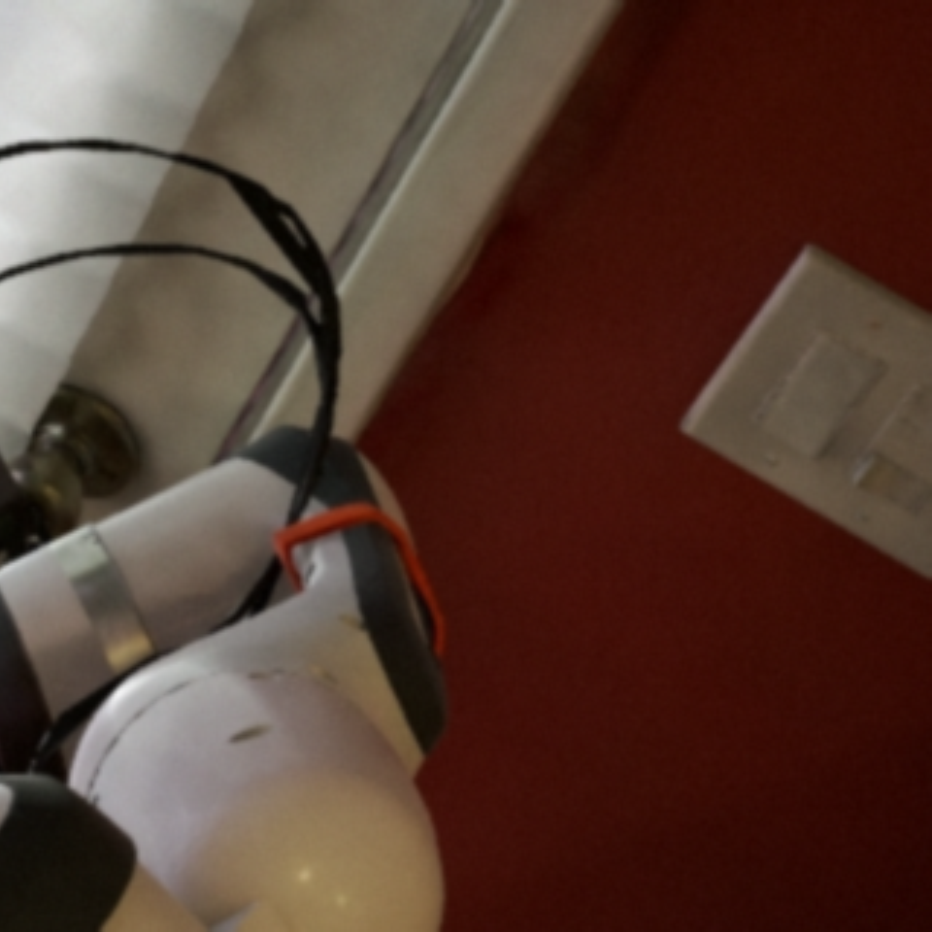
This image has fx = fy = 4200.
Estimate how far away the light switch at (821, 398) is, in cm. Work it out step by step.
Actual size ≈ 2.8 cm
Endpoints: (789, 376), (844, 415)
Size in the image = sqrt((844 - 789)^2 + (415 - 376)^2) = 67 px
Distance = focal length * actual size / size in the image = 4200 * 2.8 / 67 = 175.5 cm
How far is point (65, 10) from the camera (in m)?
1.76
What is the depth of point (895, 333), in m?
1.70
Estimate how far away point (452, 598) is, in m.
1.92
